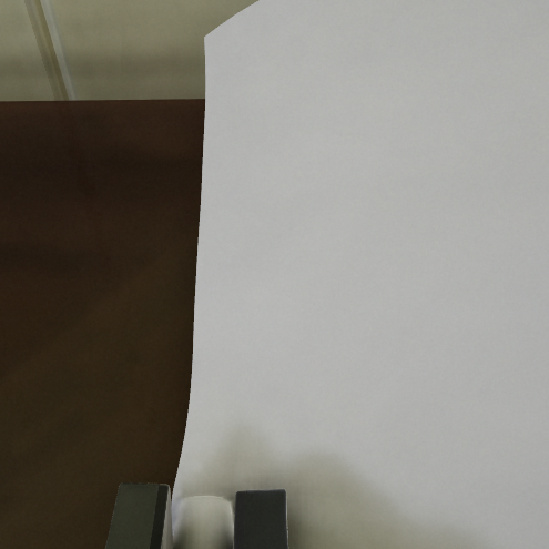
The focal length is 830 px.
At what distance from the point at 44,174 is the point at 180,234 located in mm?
44

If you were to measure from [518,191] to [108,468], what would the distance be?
0.112m

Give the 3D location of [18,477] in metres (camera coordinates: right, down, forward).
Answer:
(-0.060, 0.047, 0.191)

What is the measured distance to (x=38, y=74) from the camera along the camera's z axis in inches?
10.65

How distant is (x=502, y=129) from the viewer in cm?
14.7

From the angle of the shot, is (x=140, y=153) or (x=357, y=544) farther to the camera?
(x=140, y=153)

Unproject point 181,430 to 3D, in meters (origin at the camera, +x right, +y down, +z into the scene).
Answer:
(-0.022, 0.037, 0.197)

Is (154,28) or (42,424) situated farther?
(154,28)

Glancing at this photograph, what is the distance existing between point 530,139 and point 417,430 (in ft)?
0.177

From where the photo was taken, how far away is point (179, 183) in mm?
232

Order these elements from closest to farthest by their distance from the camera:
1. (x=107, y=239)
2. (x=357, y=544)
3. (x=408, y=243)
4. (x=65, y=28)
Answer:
(x=357, y=544)
(x=408, y=243)
(x=107, y=239)
(x=65, y=28)

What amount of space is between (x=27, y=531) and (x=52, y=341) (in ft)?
0.155

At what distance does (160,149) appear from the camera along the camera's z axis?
23.8 centimetres

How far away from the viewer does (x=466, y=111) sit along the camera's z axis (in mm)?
152

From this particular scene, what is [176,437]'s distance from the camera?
196mm

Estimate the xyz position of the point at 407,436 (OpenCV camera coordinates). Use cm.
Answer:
(2.1, 2.5, 12.9)

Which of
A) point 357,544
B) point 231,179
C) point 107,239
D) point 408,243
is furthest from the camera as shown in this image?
point 107,239

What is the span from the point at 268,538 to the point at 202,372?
5.1 centimetres

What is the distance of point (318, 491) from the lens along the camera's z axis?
13.0cm

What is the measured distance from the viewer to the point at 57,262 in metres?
0.219

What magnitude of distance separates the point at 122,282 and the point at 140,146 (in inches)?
1.75

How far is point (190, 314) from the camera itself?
21.2 centimetres

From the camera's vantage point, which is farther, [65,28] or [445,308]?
[65,28]
